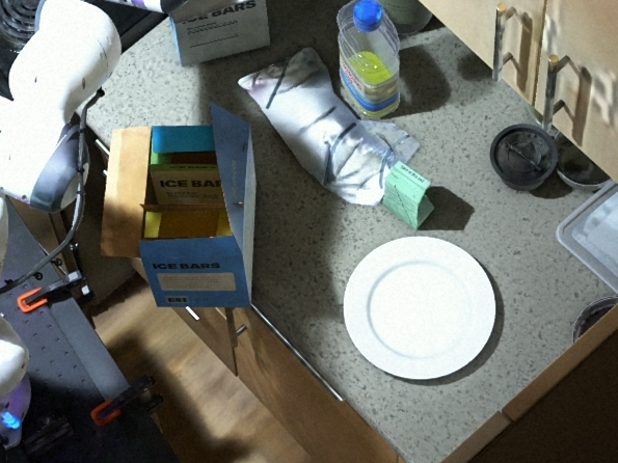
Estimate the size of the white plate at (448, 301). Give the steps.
True size ~ 22.2 cm
Opposite edges: (343, 307), (495, 307)
Size in the image = 495 - 343 = 152 px
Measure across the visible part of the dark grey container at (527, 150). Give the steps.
True size ~ 10.0 cm
Opposite edges: (499, 132), (545, 178)
Size in the image = sqrt((545 - 499)**2 + (178 - 132)**2) = 65 px
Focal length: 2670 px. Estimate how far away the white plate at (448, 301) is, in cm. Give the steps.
Depth = focal length * true size / size in the image = 2670 * 22.2 / 152 = 390.0 cm
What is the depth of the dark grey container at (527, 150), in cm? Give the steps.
Depth = focal length * true size / size in the image = 2670 * 10.0 / 65 = 410.8 cm
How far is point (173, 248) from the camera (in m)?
3.759
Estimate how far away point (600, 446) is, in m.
2.445
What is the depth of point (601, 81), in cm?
318.8
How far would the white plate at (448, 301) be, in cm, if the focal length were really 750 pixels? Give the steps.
Depth = focal length * true size / size in the image = 750 * 22.2 / 152 = 109.5 cm
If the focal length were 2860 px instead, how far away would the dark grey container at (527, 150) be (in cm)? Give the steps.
Depth = focal length * true size / size in the image = 2860 * 10.0 / 65 = 440.0 cm
